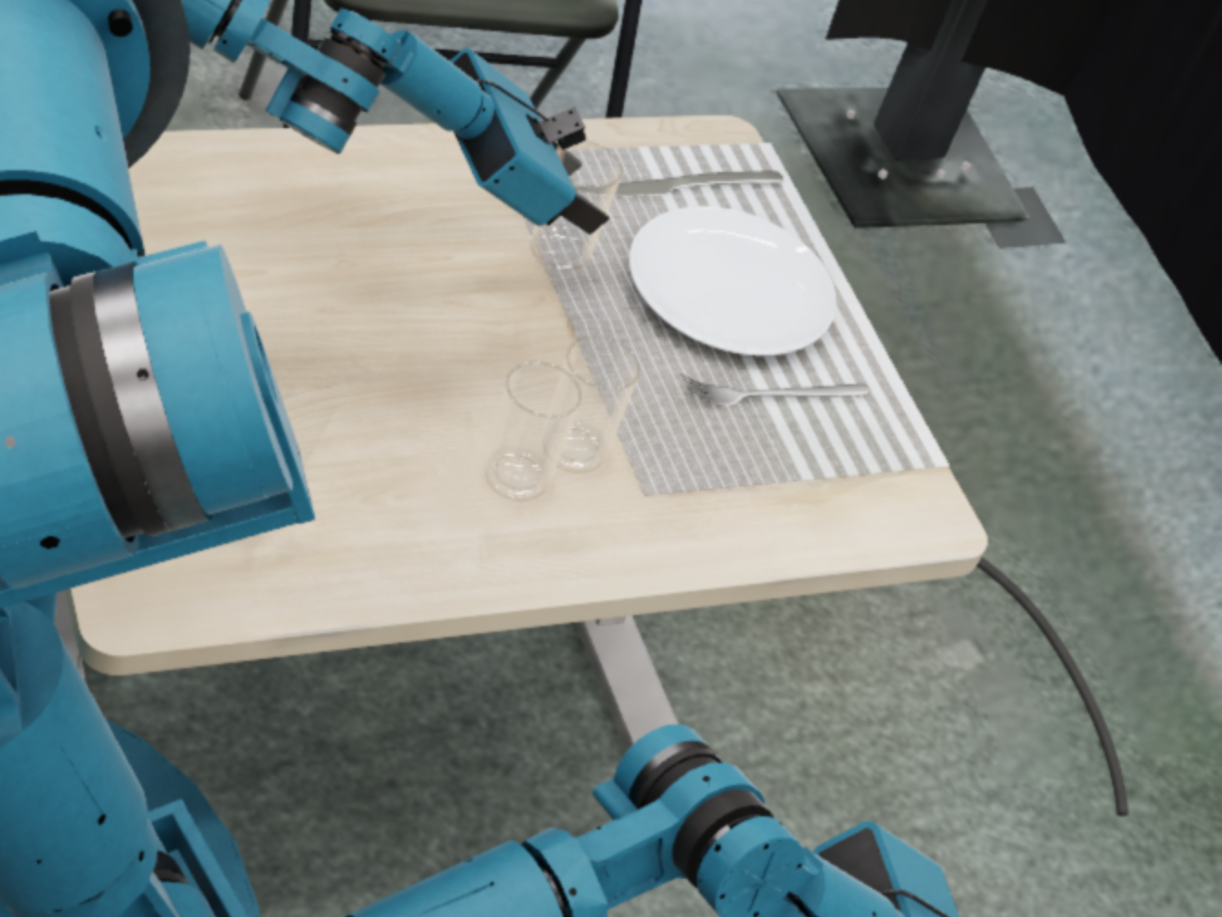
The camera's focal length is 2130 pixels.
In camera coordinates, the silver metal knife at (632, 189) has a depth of 2.1 m.
